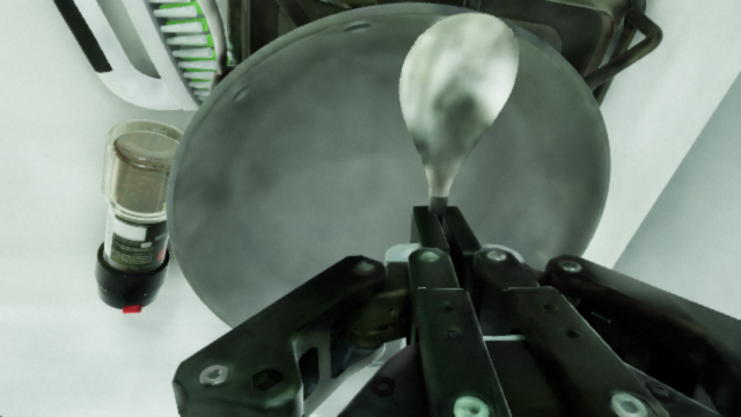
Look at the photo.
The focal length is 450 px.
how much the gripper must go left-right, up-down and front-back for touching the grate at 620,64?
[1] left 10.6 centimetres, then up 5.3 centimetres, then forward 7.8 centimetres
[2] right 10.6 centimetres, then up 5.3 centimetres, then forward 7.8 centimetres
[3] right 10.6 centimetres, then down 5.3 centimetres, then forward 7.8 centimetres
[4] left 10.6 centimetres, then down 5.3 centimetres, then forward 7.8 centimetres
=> 2
